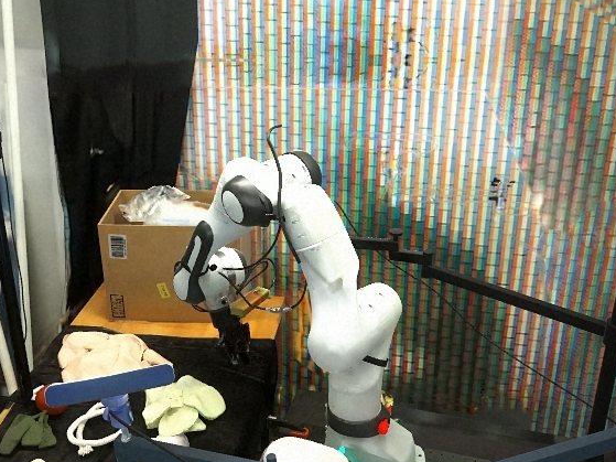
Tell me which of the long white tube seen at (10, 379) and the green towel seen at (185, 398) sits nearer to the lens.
the green towel

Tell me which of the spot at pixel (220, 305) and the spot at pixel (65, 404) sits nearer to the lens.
the spot at pixel (65, 404)

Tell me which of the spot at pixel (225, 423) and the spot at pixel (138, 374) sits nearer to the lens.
the spot at pixel (138, 374)

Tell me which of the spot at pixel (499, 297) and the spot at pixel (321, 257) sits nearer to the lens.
the spot at pixel (321, 257)

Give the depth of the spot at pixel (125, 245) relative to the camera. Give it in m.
2.19 m

